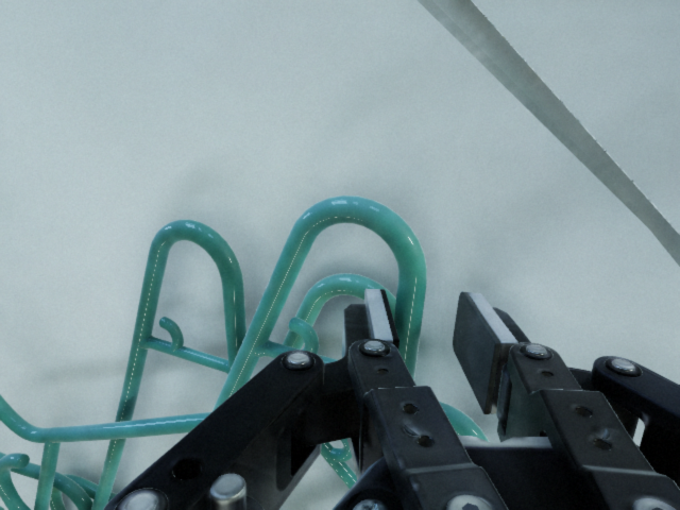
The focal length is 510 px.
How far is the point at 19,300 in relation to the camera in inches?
11.70

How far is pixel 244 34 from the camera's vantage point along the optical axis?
7.33 inches

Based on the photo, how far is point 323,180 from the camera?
0.191 metres

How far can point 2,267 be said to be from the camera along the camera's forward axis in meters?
0.294

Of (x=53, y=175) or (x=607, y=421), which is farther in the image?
(x=53, y=175)

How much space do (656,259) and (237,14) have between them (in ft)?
0.534

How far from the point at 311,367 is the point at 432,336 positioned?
0.089m

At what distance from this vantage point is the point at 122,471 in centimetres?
30.7

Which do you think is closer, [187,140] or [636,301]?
[636,301]

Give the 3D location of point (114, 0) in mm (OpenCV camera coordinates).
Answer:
(-91, -103, 205)

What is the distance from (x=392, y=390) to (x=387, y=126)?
104 millimetres

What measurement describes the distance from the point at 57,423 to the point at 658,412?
334 millimetres

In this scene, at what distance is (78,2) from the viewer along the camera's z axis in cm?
21.3

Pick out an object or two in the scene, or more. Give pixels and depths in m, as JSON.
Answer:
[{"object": "green hanger", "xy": [375, 218], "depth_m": 0.148}]

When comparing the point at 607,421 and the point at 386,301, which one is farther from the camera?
the point at 386,301

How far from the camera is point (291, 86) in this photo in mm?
185

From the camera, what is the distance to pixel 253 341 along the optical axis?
18.2cm

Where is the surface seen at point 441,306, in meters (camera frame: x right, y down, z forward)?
(0.037, 0.019, 0.187)
